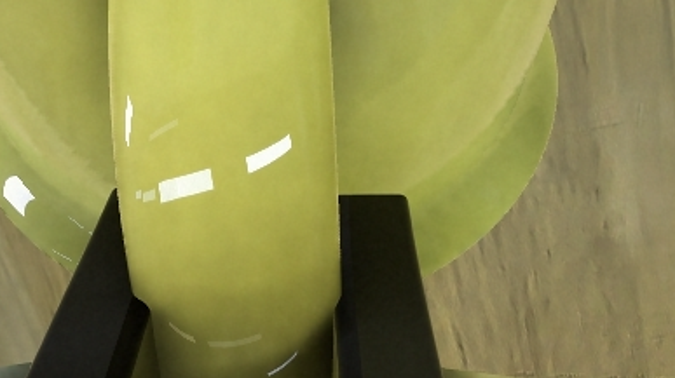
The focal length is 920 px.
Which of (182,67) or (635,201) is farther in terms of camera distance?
(635,201)

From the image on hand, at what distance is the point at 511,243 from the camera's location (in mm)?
239

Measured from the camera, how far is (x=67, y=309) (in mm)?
66

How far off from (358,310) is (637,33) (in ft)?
0.562

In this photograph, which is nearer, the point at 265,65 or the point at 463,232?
the point at 265,65

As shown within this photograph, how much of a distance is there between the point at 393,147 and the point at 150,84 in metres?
0.048

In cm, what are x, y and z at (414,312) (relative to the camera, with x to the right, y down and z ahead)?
(0.6, 0.9, 6.8)

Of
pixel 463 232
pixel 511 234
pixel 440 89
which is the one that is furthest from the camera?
pixel 511 234

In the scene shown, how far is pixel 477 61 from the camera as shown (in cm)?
10.3

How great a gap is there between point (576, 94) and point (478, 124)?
11.4 centimetres

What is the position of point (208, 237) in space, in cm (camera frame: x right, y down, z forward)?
(-0.9, 0.3, 6.3)

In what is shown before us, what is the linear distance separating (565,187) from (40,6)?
0.170 m

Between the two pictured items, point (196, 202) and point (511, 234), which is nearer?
point (196, 202)

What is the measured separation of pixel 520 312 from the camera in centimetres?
24.7

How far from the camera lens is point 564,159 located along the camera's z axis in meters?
0.230

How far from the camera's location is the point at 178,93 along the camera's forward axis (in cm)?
6.3

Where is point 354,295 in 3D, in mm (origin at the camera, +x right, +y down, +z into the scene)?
(1, 8, 70)

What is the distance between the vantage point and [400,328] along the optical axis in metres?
0.066

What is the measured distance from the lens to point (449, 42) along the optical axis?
0.096 m

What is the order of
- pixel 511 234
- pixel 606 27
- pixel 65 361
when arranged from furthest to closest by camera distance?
1. pixel 511 234
2. pixel 606 27
3. pixel 65 361

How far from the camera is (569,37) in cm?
21.8
